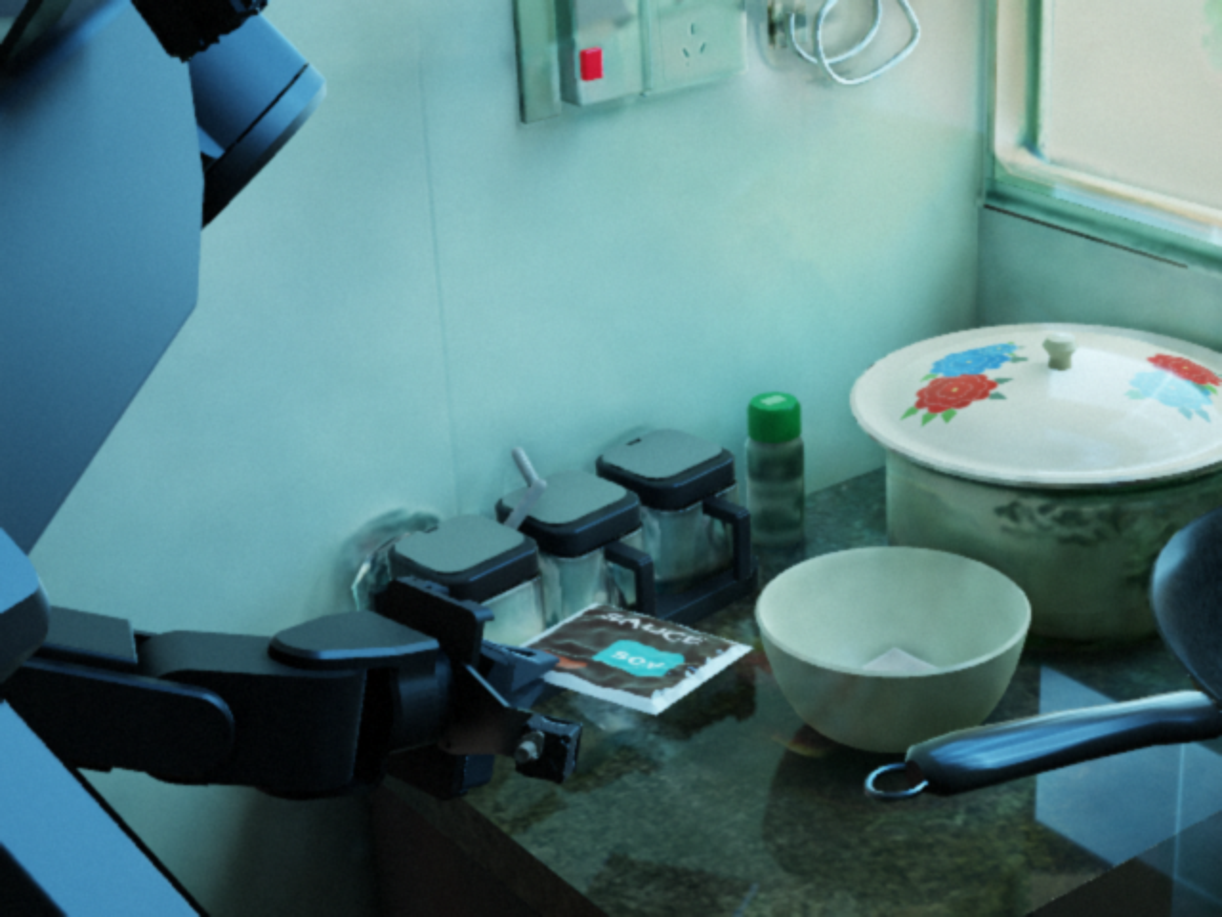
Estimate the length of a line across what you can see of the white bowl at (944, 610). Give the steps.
Physical size ≈ 14.5 cm
Edge pixels: (766, 649), (1021, 649)
Size in pixels = 1021 - 766 = 255 px
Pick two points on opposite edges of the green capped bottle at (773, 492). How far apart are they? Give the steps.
Physical size ≈ 4.0 cm
Edge pixels: (747, 493), (803, 491)
Size in pixels = √((803 - 747)² + (493 - 491)²) = 56 px
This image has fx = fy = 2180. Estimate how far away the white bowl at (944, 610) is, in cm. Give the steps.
Distance from the camera = focal length · physical size / size in pixels = 2180 · 14.5 / 255 = 124.0 cm
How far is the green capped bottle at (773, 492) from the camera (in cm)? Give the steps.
Distance from the camera = focal length · physical size / size in pixels = 2180 · 4.0 / 56 = 155.7 cm
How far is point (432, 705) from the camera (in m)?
1.076
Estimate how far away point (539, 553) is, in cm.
137.8
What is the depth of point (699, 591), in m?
1.448
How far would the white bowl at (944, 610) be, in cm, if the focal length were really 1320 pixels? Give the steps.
Distance from the camera = focal length · physical size / size in pixels = 1320 · 14.5 / 255 = 75.1 cm
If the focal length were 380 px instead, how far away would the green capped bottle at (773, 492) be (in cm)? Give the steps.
Distance from the camera = focal length · physical size / size in pixels = 380 · 4.0 / 56 = 27.1 cm
